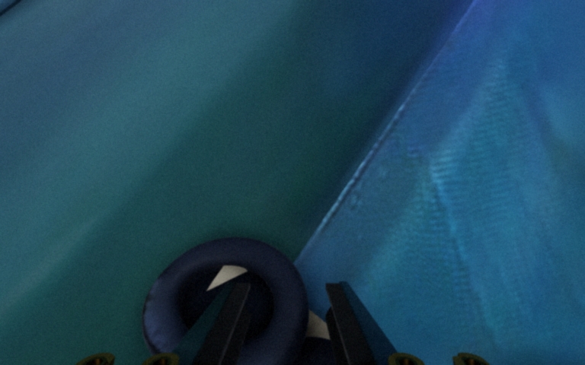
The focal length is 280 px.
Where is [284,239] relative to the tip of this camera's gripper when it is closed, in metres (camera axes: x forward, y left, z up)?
(0.051, 0.003, 0.023)

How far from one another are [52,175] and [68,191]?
2.3 cm

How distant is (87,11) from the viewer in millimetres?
293

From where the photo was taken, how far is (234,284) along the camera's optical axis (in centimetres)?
15.1

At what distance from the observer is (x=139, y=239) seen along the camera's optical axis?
0.212m

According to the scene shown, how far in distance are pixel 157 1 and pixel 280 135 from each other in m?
0.207

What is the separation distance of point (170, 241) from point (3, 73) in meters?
0.243

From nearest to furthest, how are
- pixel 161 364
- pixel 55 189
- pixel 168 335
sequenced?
pixel 161 364, pixel 168 335, pixel 55 189

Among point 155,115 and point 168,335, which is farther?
point 155,115

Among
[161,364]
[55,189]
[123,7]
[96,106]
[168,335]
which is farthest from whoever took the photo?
[123,7]

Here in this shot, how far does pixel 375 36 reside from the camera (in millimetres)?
269

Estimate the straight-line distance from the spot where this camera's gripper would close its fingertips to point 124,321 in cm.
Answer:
12.1

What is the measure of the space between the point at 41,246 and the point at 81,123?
0.106m

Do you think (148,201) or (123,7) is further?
(123,7)

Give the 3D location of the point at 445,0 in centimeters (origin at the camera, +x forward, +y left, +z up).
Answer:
(28.2, -15.1, 18.1)

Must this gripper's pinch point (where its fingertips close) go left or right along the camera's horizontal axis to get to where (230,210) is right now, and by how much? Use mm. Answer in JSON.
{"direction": "left", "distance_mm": 45}

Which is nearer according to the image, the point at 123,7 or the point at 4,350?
the point at 4,350

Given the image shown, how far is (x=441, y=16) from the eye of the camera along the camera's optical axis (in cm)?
27.5

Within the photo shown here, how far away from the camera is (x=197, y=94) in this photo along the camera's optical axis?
9.99 inches

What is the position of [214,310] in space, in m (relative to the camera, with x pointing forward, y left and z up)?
(0.121, 0.033, -0.055)

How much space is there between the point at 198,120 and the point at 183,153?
3.3 centimetres

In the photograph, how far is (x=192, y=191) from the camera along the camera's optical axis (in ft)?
0.732

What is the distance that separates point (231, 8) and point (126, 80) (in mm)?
125

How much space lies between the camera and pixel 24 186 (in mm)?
229

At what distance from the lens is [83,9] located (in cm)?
29.4

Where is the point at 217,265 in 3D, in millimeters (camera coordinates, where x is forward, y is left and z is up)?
(183, 48, -54)

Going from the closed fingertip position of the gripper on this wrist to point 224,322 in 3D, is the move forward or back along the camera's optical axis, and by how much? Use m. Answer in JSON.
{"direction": "back", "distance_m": 0.044}
